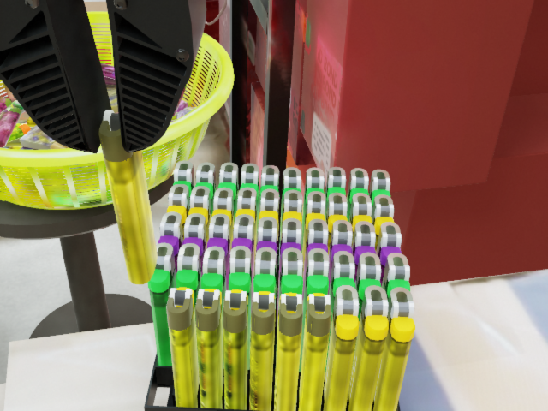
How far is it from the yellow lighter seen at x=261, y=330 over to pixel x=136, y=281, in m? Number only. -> 0.057
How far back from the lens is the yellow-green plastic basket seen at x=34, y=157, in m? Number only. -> 0.594
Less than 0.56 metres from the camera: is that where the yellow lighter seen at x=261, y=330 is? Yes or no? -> yes
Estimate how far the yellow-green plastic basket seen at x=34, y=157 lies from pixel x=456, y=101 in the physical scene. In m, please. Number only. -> 0.492
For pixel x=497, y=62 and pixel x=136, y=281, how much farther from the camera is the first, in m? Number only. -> 0.509
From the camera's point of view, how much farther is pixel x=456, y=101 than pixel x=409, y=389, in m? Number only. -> 0.451
